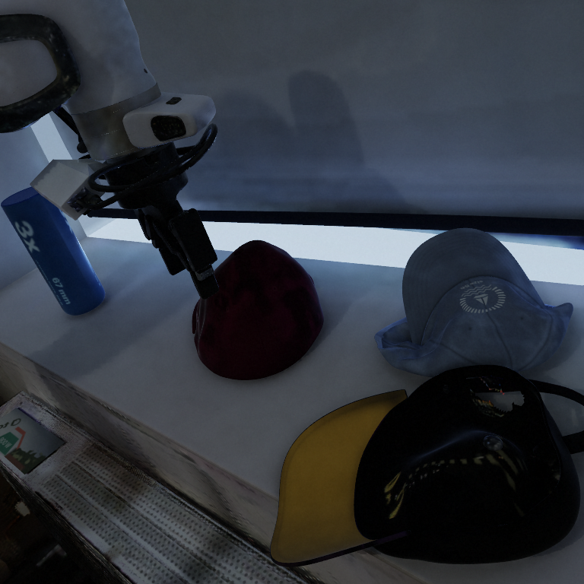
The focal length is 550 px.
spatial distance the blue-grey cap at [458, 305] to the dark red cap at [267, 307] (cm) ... 21.2
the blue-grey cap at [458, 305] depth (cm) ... 58.4
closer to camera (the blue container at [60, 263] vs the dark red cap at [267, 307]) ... dark red cap
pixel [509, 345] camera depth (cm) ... 52.9
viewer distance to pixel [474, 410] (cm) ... 51.9
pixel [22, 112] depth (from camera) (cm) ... 46.3
